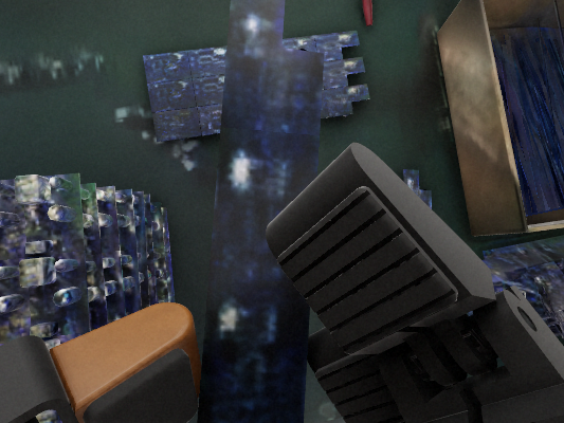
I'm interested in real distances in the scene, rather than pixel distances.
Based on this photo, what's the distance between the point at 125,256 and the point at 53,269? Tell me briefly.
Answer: ~4.6 centimetres
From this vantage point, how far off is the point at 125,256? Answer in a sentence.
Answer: The depth is 20.0 centimetres.
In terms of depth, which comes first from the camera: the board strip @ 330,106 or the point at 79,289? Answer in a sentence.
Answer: The point at 79,289 is closer to the camera.
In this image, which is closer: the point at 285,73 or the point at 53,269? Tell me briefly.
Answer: The point at 285,73.
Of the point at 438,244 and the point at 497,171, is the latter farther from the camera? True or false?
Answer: true
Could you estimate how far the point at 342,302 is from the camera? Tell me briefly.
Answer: Roughly 5.2 centimetres from the viewpoint.
